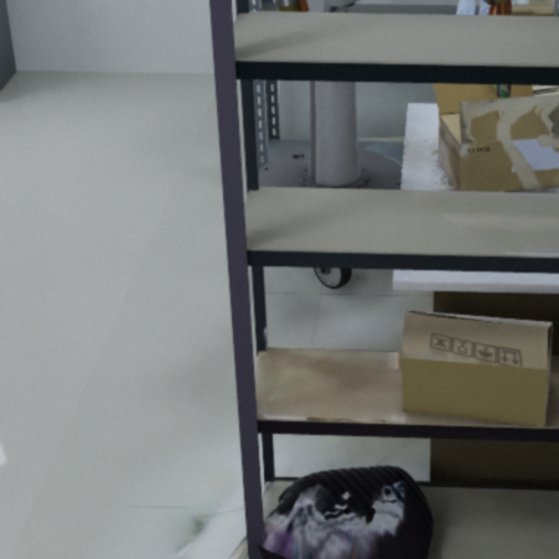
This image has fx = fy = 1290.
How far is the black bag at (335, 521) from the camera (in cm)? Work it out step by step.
Physical size ≈ 41.5 cm
Opposite edges: (271, 511), (432, 538)
Size in pixels = √((432 - 271)² + (538 - 511)²) = 163 px
Depth = focal length × physical size / size in pixels = 1290 × 41.5 / 163 = 328.4 cm
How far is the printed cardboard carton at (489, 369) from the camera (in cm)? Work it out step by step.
Physical size ≈ 34.1 cm
Opposite edges: (401, 362), (550, 374)
Size in pixels = √((550 - 401)² + (374 - 362)²) = 149 px
Depth = focal length × physical size / size in pixels = 1290 × 34.1 / 149 = 295.2 cm
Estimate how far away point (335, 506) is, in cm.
321.8
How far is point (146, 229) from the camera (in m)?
5.023
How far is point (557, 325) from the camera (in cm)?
329.2
